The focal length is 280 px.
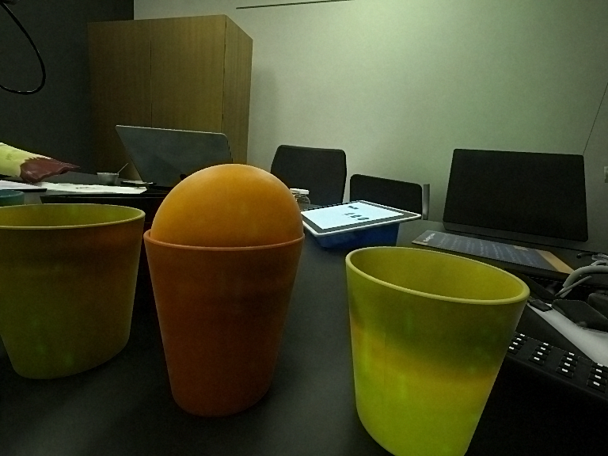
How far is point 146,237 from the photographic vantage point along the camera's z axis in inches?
4.71

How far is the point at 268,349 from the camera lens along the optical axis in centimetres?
13.7

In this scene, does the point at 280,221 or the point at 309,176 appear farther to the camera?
the point at 309,176

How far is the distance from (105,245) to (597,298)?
0.453 metres

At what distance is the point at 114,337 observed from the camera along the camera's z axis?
0.535 ft

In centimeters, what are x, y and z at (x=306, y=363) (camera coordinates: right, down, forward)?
(0.2, 8.8, 18.1)

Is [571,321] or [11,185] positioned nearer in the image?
[571,321]

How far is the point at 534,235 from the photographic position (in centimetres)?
86.2

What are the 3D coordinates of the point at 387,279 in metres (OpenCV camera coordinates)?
(0.051, 0.032, 0.170)

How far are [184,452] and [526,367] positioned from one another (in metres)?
0.200

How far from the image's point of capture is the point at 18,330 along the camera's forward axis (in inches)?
5.35

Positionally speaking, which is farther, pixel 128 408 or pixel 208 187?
pixel 128 408

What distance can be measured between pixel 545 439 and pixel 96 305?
0.244m

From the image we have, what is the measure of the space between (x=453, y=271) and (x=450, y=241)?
517 mm

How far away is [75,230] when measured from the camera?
0.131 metres

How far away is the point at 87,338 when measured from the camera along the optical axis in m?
0.149

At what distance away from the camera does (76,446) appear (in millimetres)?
116
